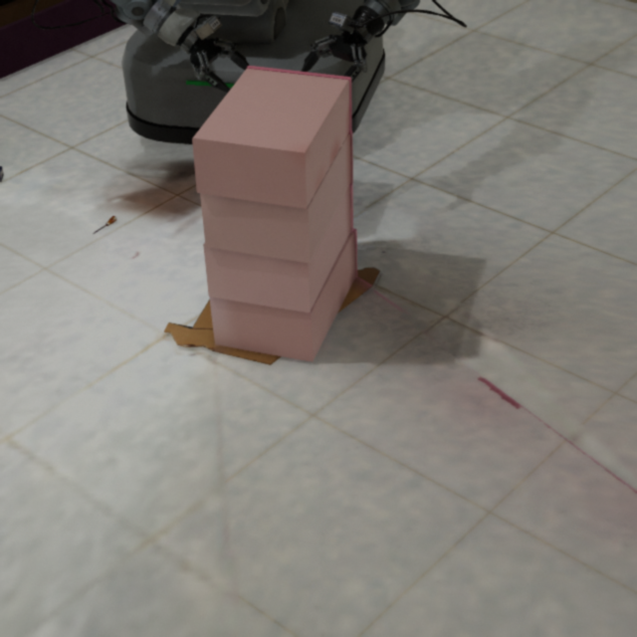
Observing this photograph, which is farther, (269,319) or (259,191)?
(269,319)

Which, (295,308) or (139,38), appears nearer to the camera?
(295,308)

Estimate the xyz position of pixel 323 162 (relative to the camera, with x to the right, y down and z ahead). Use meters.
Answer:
(0.010, -0.279, 2.234)

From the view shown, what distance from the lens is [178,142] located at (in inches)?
118.47

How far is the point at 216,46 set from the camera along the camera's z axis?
8.846 ft

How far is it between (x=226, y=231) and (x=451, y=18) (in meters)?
0.673

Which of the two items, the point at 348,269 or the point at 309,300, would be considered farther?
the point at 348,269

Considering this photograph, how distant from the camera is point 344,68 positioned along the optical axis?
290.7 cm

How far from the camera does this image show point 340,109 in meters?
2.296

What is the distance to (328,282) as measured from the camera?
2408 mm

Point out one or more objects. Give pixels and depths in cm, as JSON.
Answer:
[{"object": "pink box", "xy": [303, 131], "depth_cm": 215.9}, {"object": "brown cardboard sheet", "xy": [183, 336], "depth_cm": 246.3}]

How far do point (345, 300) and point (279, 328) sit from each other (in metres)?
0.232

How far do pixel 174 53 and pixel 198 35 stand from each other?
0.996 feet

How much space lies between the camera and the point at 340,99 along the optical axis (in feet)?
7.493

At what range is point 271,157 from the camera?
2124mm

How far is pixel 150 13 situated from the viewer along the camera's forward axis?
2.648 meters

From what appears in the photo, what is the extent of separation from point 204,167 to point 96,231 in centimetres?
70.8

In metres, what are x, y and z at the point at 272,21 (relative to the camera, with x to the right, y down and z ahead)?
(-0.108, -0.694, 2.917)
